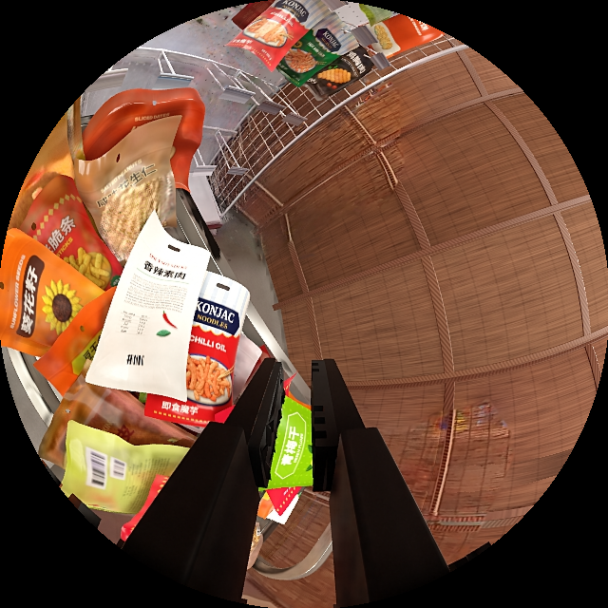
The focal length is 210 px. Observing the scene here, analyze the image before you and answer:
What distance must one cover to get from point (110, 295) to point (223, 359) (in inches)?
7.28

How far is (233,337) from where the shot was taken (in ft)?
1.037

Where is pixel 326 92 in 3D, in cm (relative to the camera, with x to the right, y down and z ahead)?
(7.3, -68.7, 43.6)

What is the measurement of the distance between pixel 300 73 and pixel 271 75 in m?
0.300

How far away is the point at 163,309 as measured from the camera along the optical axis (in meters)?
0.226

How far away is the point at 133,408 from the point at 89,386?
0.062 meters

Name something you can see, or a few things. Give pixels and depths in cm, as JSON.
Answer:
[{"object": "orange-red packet", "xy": [185, 106], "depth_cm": 17.0}, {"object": "white wire rack", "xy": [236, 94], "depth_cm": 31.6}]

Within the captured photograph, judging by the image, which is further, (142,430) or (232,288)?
(232,288)

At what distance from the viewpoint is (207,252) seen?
0.320 m

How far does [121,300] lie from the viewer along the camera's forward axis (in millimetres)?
195

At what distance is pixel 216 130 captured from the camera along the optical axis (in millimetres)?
641

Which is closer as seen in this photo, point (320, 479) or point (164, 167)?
point (320, 479)

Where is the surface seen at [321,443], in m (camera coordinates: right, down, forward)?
(0.003, 0.023, 0.030)

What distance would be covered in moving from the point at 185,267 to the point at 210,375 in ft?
0.539

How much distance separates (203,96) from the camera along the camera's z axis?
44.5cm

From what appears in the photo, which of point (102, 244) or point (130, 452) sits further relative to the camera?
point (102, 244)

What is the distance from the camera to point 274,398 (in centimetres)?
4.7

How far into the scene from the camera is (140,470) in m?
0.135
